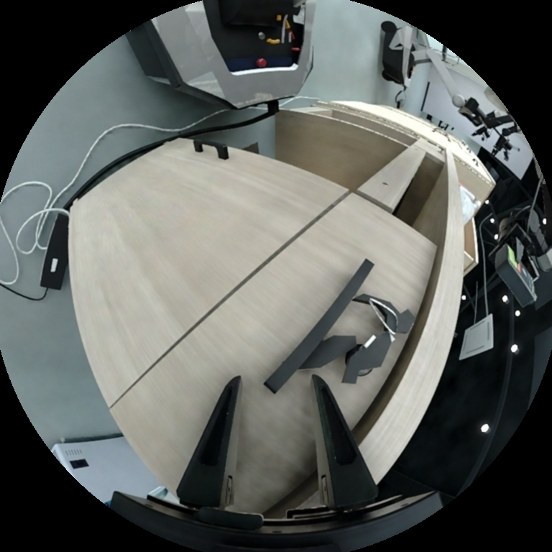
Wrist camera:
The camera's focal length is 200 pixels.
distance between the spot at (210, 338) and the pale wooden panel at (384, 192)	25.4 cm
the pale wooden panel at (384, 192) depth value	21.4 cm
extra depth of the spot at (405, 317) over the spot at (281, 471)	3.6 cm
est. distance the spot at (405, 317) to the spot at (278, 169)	23.4 cm
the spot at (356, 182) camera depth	68.3 cm
